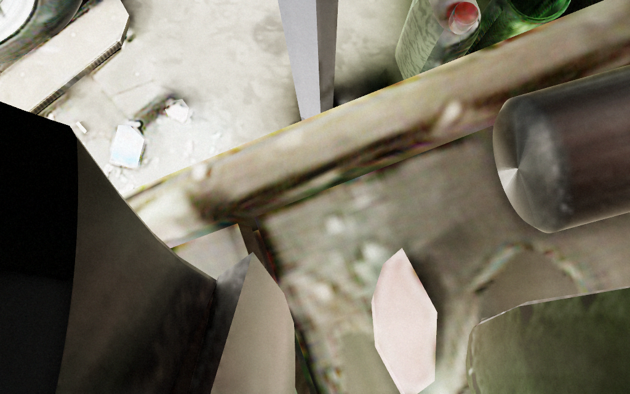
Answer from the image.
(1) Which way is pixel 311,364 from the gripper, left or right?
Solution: left
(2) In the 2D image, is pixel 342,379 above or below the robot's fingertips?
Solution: below
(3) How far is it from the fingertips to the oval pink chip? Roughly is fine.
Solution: roughly 0.02 m
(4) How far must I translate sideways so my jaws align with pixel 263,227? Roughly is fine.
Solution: left 0.02 m
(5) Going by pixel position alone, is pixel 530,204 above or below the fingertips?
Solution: above
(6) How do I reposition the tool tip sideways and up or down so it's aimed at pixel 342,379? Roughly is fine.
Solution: left 0.01 m / down 0.03 m
